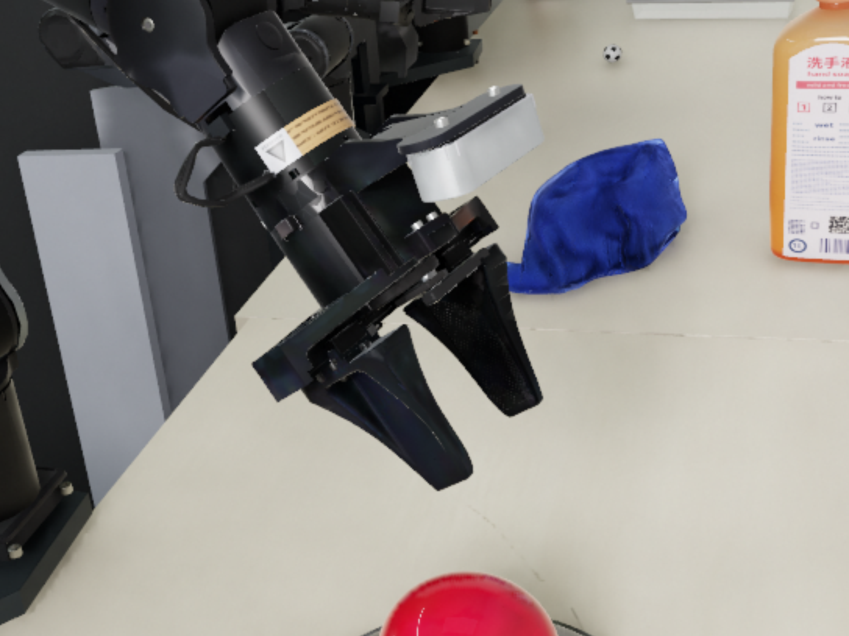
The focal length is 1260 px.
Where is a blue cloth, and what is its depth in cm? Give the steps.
Pixel: (631, 184)
Opposite edges: (526, 239), (680, 191)
Size in pixels = √((680 − 526)² + (239 − 191)²) = 161 px
True size ≈ 14.9 cm
Depth = focal length × true size / size in pixels = 1260 × 14.9 / 161 = 116.6 cm
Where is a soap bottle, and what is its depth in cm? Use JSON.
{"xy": [815, 116], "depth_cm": 104.6}
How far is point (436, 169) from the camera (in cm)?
48.2
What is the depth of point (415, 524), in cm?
82.5
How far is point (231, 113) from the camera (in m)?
0.532
